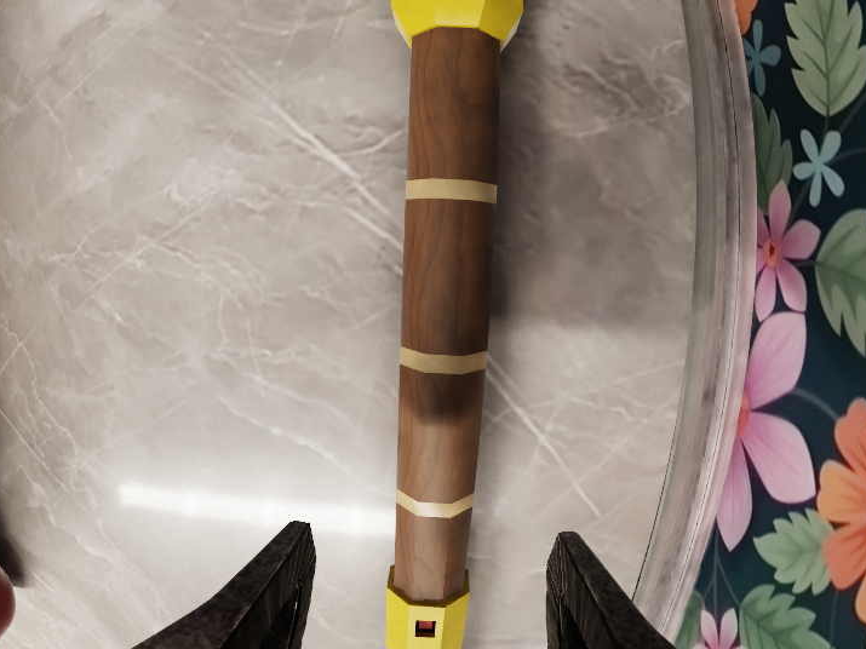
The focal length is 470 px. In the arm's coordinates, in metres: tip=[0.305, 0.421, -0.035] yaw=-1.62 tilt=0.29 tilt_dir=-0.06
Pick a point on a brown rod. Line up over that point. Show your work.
Brown rod: at (460, 102)
Where the gripper would land: (435, 481)
Gap right in the image ≈ 0.001 m
Gap up in the image ≈ 0.103 m
Image right, in the arm's axes = (cos(yaw), sin(yaw)) = (cos(-1.62), sin(-1.62)) = (-0.049, -0.999)
Image up, in the arm's axes = (-sin(yaw), cos(yaw)) = (0.999, -0.049)
Move = gap right * image right + gap up * image up = 0.001 * (-0.049, -0.999) + 0.103 * (0.999, -0.049) = (0.103, -0.006) m
Goal = tip + move = (0.305, 0.421) + (0.103, -0.006) = (0.408, 0.415) m
Distance to move = sqrt(0.103^2 + (-0.006)^2) = 0.103 m
Already lined up (within 0.02 m)? 0.103 >= 0.02, so no
